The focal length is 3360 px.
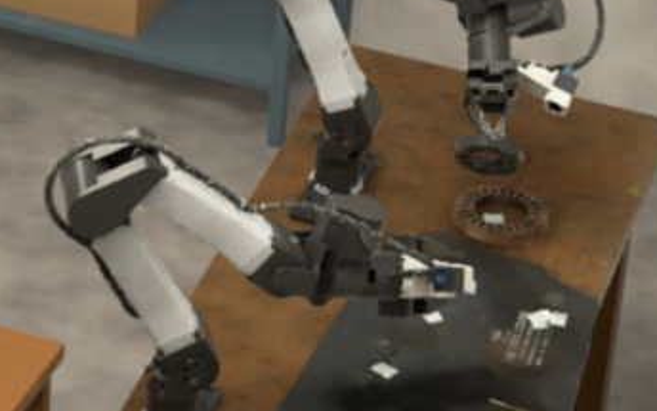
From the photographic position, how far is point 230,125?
6.154 m

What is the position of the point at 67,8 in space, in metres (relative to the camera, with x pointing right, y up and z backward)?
(-0.478, 0.361, -6.159)

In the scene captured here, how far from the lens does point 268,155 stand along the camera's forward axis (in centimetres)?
607.3

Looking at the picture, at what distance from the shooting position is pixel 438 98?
4853mm

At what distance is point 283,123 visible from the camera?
19.928 feet

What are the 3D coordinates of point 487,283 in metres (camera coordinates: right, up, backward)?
(0.211, -0.104, -4.441)

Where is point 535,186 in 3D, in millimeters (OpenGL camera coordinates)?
(288, 27, -4666)

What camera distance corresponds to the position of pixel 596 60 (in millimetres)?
6237

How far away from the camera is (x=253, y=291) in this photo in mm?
4392

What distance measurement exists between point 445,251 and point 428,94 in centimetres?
80.0

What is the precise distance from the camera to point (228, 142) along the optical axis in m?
6.102

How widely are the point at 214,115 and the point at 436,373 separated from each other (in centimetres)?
199.0

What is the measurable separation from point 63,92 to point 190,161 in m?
0.323

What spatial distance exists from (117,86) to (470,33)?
1.927 m

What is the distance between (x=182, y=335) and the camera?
4.006 metres

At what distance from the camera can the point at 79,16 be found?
6.159 m

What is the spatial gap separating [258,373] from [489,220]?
1.642 ft
